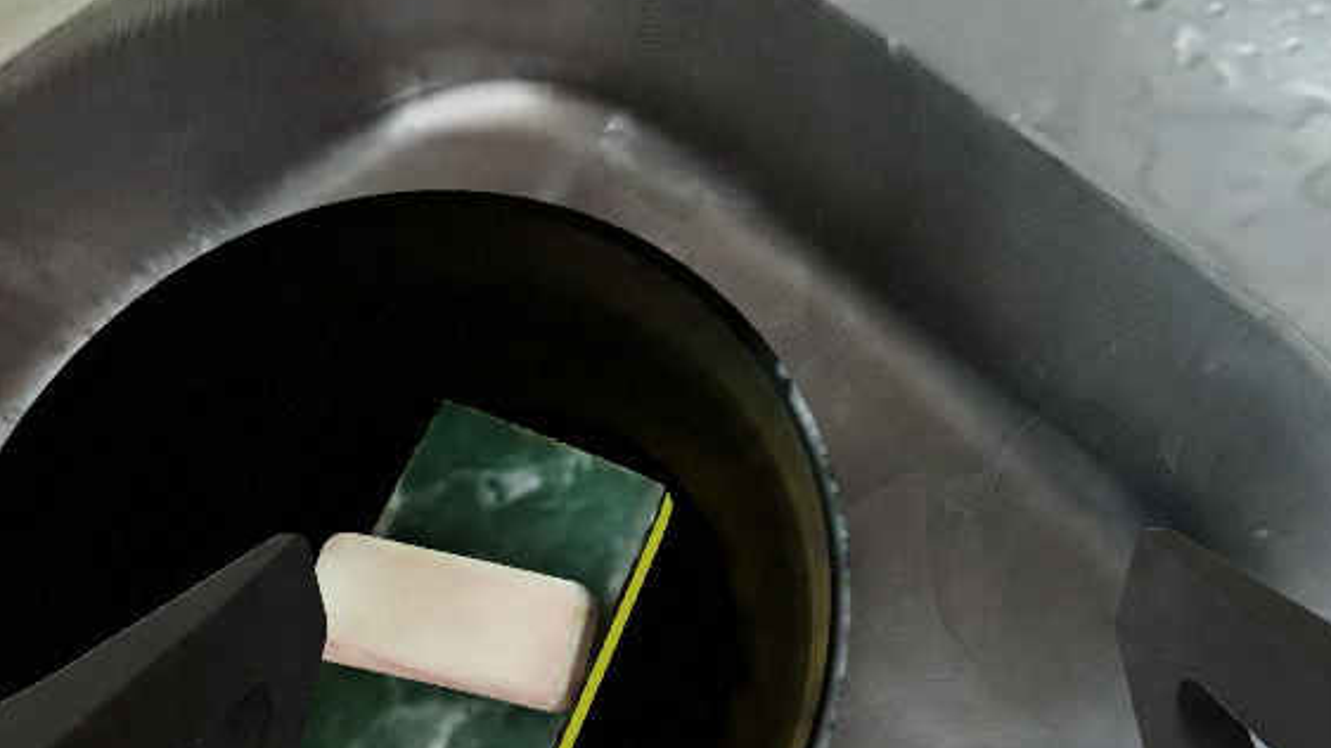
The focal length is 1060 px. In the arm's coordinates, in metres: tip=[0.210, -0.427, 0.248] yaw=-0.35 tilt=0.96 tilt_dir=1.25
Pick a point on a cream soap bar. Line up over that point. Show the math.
Cream soap bar: pixel (446, 637)
Spot straight below the gripper: (739, 713)
Offset right in the picture ≈ -0.075 m
Offset up in the picture ≈ 0.016 m
Picture right, in the arm's axes = (cos(yaw), sin(yaw)) = (cos(-0.35), sin(-0.35)) = (0.939, -0.343)
Picture up, in the arm's axes = (-sin(yaw), cos(yaw)) = (0.343, 0.939)
Move = offset right * picture right + offset up * picture up = -0.075 * (0.939, -0.343) + 0.016 * (0.343, 0.939) = (-0.065, 0.041) m
Goal = tip + move = (0.210, -0.427) + (-0.065, 0.041) = (0.145, -0.386) m
Length of the move = sqrt((-0.065)^2 + 0.041^2) = 0.077 m
Already lined up (within 0.02 m)? 0.077 >= 0.02, so no
